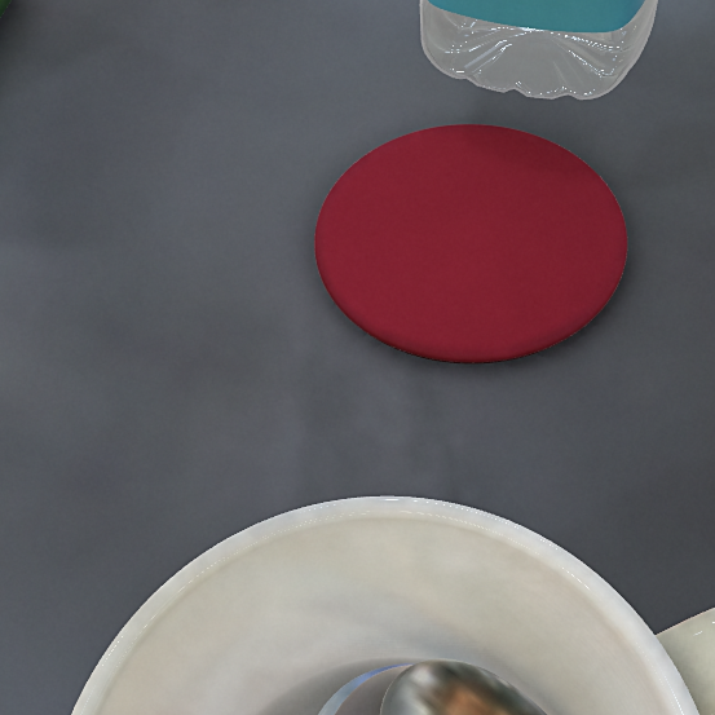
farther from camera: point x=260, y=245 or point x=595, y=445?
point x=260, y=245
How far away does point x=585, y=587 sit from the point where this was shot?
12.0 cm
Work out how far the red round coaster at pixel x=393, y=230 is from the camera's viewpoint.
27.5 cm
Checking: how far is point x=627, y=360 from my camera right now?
24.8 cm
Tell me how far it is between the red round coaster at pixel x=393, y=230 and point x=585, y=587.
16.9 cm
